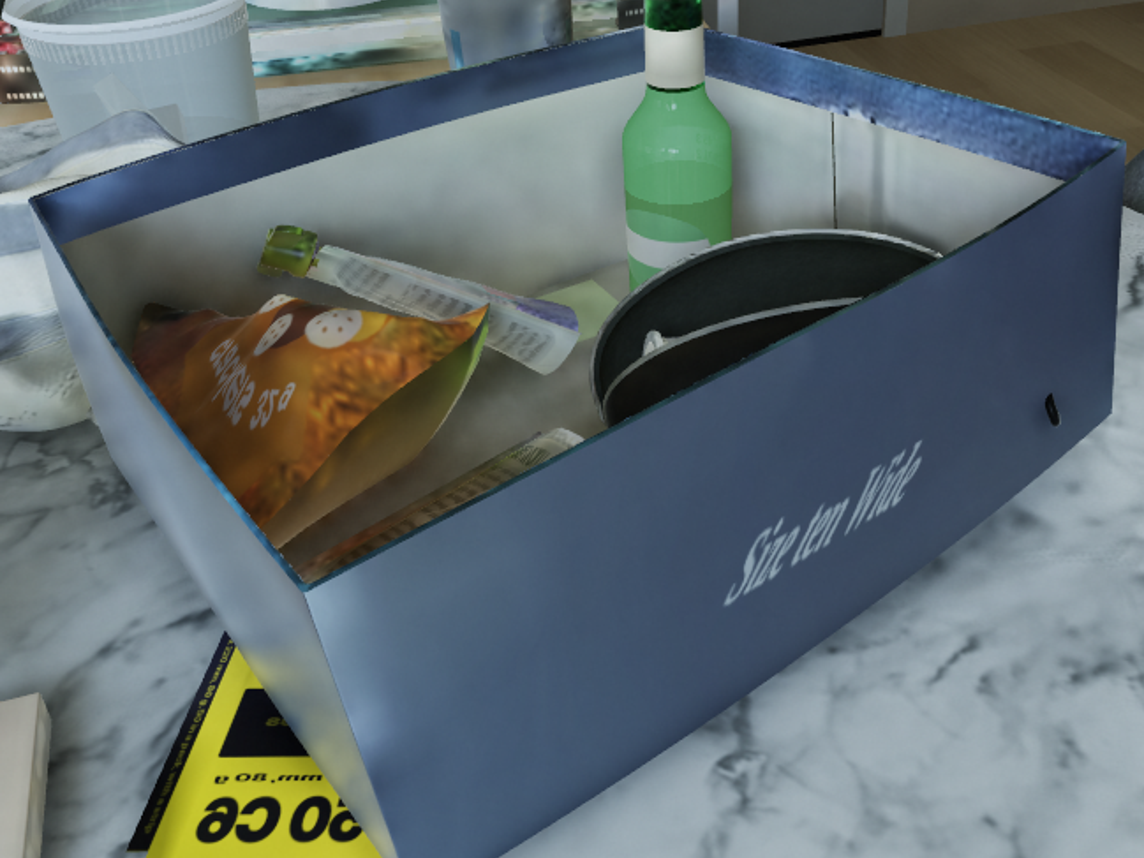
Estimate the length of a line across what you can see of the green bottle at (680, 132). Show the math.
Actual span ≈ 4.6 cm
Edges: (624, 132), (731, 132)
Span in the image = 731 − 624 = 107 px
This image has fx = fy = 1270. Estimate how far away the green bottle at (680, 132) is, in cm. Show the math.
Depth = focal length × actual span / span in the image = 1270 × 4.6 / 107 = 54.6 cm
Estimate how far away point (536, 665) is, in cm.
33.5
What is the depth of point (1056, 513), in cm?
48.1
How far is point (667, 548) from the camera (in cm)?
34.9
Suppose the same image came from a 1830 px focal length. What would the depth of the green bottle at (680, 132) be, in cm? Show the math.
Depth = focal length × actual span / span in the image = 1830 × 4.6 / 107 = 78.7 cm
